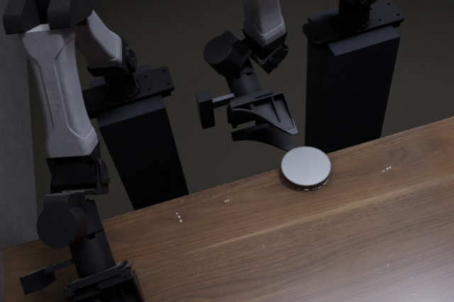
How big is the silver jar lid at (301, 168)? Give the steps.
True span: about 8.4 cm
Edges: (280, 168), (331, 168)
Span in the image = 331 - 280 = 51 px
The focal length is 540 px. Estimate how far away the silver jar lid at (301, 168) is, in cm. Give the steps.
Distance = focal length * true span / span in the image = 540 * 8.4 / 51 = 88.9 cm
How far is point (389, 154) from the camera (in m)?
0.924
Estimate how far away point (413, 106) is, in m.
2.071
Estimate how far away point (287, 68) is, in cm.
230.5
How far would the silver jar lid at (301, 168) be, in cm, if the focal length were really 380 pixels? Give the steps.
Distance = focal length * true span / span in the image = 380 * 8.4 / 51 = 62.6 cm
